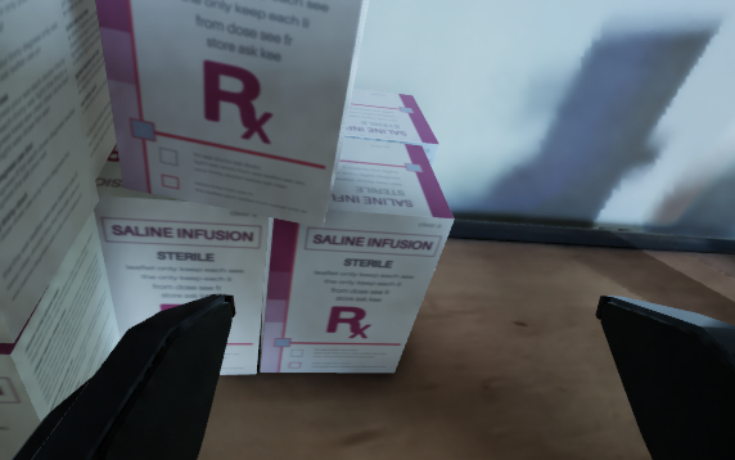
How far is the point at (x=3, y=225) from where the picture was taken?
[A] 70.2 centimetres
[B] 37.5 centimetres
[C] 10.7 centimetres
[D] 20.1 centimetres
Answer: [C] 10.7 centimetres
What's the distance to the point at (x=464, y=364) from the camera position?
[A] 28.3 centimetres
[B] 15.3 centimetres
Answer: [A] 28.3 centimetres
I'd like to know how much farther the point at (x=186, y=17) is than the point at (x=691, y=450) from where the camera is.
[A] 22.2 centimetres
[B] 14.2 centimetres
[C] 9.1 centimetres
[D] 5.8 centimetres
Answer: [D] 5.8 centimetres
